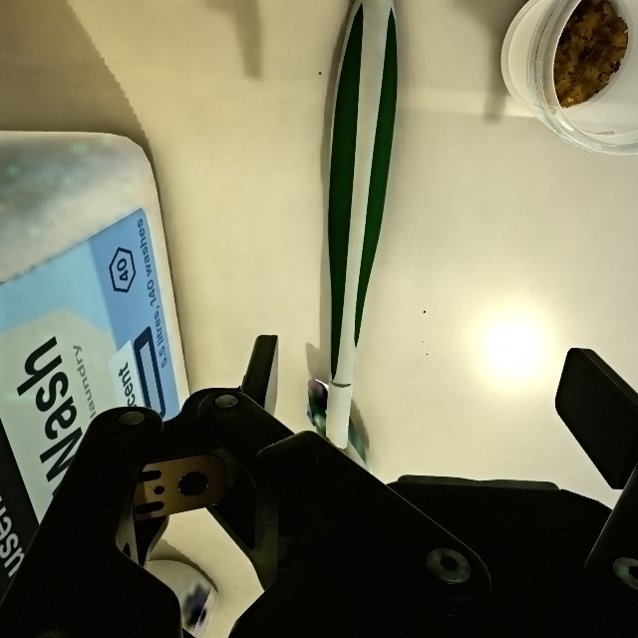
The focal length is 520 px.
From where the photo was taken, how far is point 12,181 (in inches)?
6.86

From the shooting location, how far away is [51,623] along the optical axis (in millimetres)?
65

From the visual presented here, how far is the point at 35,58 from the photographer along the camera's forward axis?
254 mm

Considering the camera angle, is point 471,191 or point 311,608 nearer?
point 311,608

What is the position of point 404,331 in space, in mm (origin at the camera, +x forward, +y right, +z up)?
(280, 46, -7)

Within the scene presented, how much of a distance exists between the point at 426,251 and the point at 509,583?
197mm

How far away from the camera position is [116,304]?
22.8cm

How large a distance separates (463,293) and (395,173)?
69mm

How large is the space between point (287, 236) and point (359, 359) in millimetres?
80

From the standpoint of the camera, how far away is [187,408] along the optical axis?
120mm

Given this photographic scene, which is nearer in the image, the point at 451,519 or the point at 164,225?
the point at 451,519

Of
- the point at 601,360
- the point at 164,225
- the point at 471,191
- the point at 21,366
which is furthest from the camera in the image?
the point at 164,225

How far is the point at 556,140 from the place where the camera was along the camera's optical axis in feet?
0.735

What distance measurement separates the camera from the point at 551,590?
0.247ft

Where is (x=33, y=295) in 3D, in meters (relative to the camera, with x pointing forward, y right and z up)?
(0.178, -0.097, 0.008)

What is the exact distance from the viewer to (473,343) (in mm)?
275
